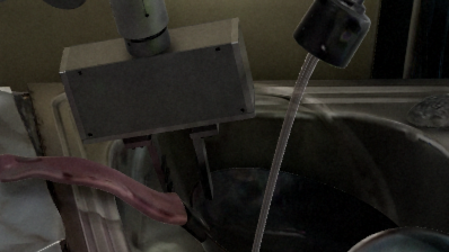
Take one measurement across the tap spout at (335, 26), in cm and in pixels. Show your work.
Real size ≈ 4.9 cm
Endpoints: (307, 9), (360, 41)
Apparent size = √((360 − 307)² + (41 − 9)²) = 62 px
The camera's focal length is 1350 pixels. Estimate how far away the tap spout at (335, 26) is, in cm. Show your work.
Distance from the camera = focal length × real size ÷ apparent size = 1350 × 4.9 ÷ 62 = 106.7 cm
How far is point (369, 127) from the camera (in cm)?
142.9
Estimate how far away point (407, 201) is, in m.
1.440
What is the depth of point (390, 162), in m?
1.437
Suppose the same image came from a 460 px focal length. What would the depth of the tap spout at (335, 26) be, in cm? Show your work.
Distance from the camera = focal length × real size ÷ apparent size = 460 × 4.9 ÷ 62 = 36.4 cm
